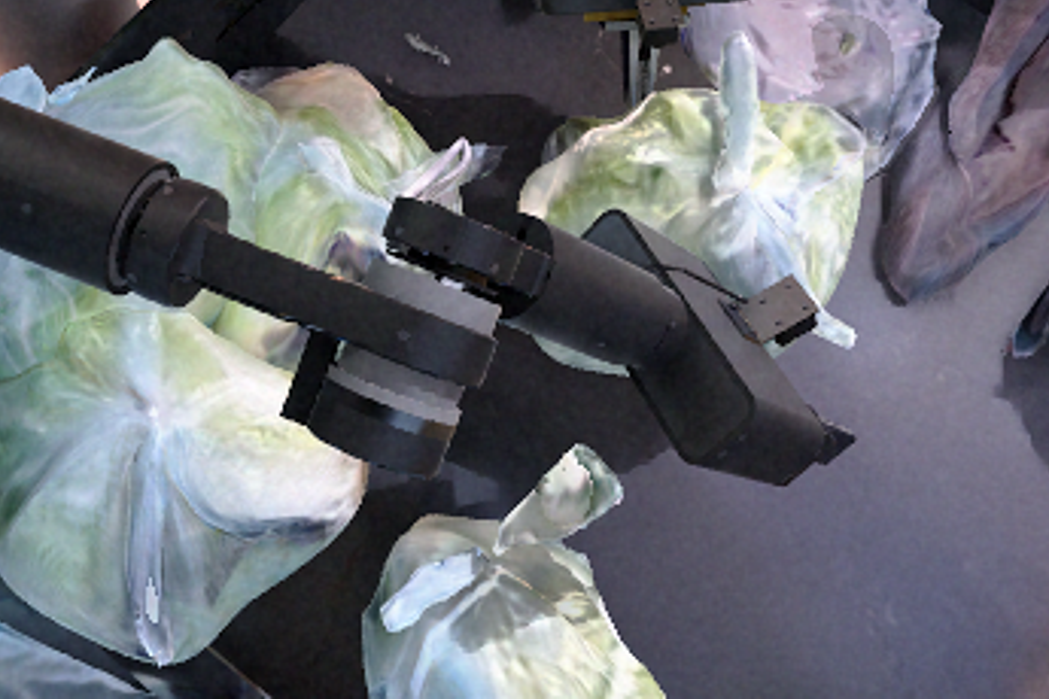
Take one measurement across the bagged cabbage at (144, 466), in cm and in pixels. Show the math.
Actual size ≈ 18.8 cm
Opposite edges: (6, 583), (268, 364)
Size in the image = √((268 - 6)² + (583 - 364)²) = 341 px
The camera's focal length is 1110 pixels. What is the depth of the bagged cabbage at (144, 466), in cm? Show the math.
Distance from the camera = focal length · actual size / size in the image = 1110 · 18.8 / 341 = 61.2 cm
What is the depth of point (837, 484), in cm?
77.2
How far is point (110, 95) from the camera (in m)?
0.626
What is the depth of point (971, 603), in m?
0.747
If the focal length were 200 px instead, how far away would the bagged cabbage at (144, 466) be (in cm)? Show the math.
Distance from the camera = focal length · actual size / size in the image = 200 · 18.8 / 341 = 11.0 cm
